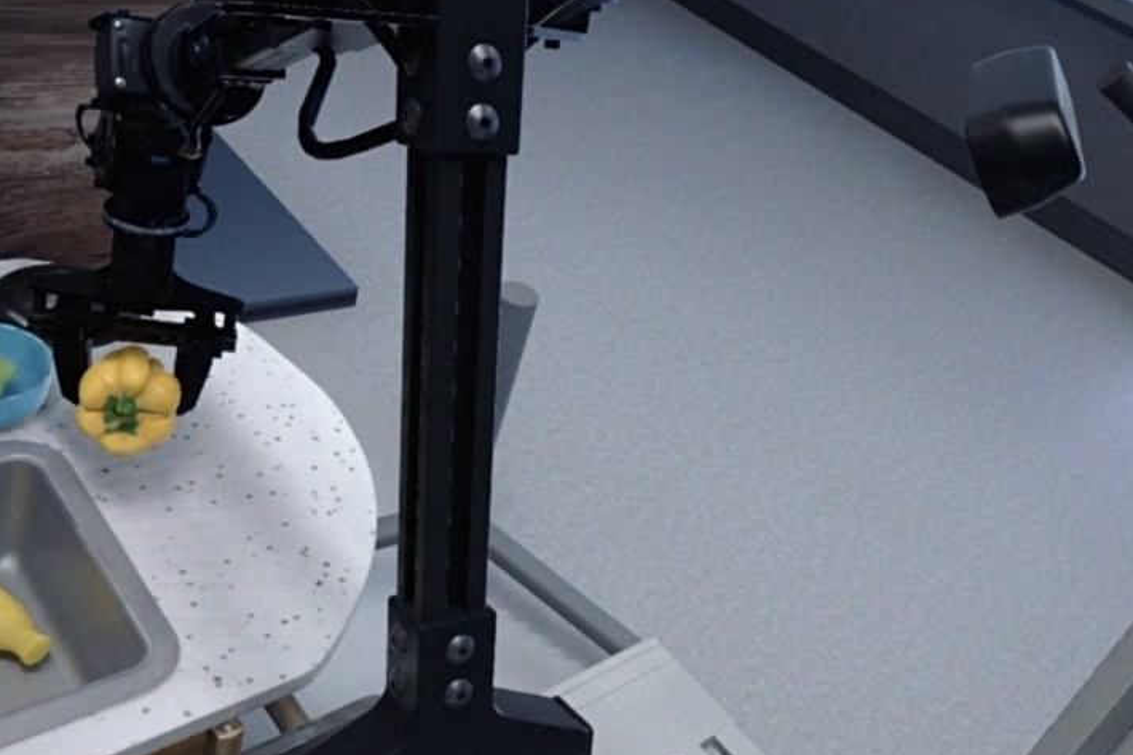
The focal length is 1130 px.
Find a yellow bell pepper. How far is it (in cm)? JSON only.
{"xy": [144, 411], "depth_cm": 57.1}
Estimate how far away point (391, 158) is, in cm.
228.9
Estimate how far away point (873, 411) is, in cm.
203.7
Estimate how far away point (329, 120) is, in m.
2.347
